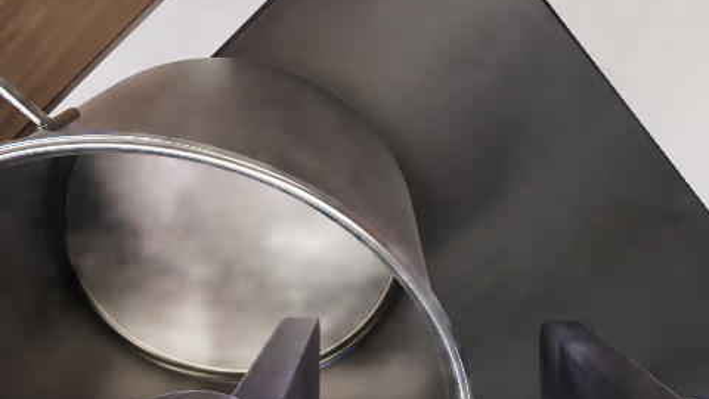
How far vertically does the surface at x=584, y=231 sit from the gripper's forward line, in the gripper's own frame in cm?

That's 1.9 cm up, gripper frame.

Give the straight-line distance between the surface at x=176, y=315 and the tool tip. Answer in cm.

8.6 cm from the fingertips.

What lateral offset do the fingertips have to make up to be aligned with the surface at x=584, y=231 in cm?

Close to 4.4 cm right.

